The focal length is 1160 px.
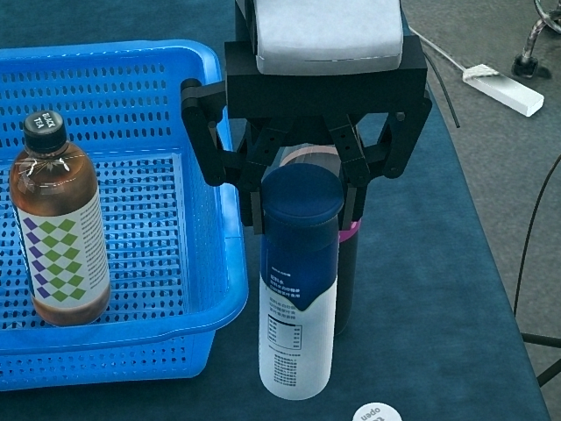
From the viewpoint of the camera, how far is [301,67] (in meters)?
0.500

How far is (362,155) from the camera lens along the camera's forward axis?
0.635 metres

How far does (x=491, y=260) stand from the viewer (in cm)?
100.8

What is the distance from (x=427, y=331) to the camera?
37.27 inches

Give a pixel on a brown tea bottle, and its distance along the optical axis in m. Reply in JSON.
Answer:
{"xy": [52, 234], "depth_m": 0.855}

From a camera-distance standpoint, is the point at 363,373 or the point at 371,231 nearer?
the point at 363,373

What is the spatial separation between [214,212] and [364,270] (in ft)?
0.503

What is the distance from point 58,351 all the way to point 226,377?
15.7 cm

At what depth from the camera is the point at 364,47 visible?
1.628 ft

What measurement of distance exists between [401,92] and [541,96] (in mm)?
1959

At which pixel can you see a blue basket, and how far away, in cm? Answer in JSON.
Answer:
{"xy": [211, 221], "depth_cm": 92.8}

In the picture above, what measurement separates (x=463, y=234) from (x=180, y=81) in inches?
11.60

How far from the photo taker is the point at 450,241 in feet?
3.356

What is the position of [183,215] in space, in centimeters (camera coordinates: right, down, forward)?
(-8.7, 0.4, 104.1)

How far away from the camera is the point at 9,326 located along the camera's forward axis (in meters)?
0.942

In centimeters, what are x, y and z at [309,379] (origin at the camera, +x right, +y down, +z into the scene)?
(1.9, 11.0, 75.3)

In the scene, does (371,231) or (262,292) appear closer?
(262,292)

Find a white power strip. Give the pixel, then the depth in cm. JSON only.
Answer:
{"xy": [504, 86], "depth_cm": 244.0}

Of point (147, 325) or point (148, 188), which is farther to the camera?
point (148, 188)

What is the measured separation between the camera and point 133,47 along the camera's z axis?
1054mm
